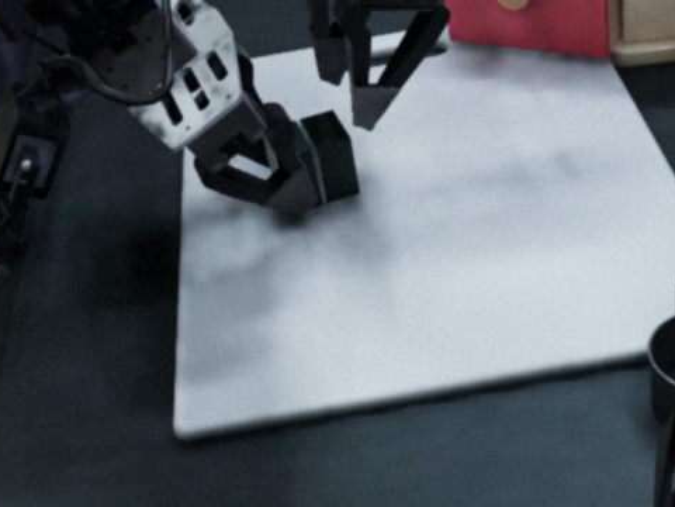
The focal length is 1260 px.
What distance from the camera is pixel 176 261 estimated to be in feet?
2.33

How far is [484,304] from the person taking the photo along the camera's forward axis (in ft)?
2.04

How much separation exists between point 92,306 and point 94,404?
0.08m

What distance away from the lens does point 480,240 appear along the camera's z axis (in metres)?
0.67

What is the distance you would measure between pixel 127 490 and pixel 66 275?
7.13 inches

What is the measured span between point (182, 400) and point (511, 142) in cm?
25.9

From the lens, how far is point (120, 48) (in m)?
0.64

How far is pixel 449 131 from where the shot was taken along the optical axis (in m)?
0.76

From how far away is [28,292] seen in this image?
2.323 feet

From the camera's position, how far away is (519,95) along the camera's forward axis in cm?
77.9

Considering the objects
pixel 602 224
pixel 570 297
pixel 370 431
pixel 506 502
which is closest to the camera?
pixel 506 502

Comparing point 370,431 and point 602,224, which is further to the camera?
point 602,224

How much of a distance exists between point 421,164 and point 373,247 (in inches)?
3.19

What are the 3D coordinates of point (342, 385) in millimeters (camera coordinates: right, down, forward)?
(2, 62, 593)

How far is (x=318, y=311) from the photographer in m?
0.64

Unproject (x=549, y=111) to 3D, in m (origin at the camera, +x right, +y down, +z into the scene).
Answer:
(0.127, -0.085, 0.758)

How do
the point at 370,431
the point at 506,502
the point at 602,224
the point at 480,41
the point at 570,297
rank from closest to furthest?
the point at 506,502, the point at 370,431, the point at 570,297, the point at 602,224, the point at 480,41

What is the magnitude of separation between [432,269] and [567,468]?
0.15 metres

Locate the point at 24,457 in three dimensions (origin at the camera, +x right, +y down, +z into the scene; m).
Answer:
(-0.148, 0.096, 0.601)

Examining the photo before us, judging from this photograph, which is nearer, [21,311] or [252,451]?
[252,451]

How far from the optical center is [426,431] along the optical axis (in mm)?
572

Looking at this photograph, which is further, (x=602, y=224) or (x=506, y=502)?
(x=602, y=224)

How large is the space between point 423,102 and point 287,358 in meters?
0.24
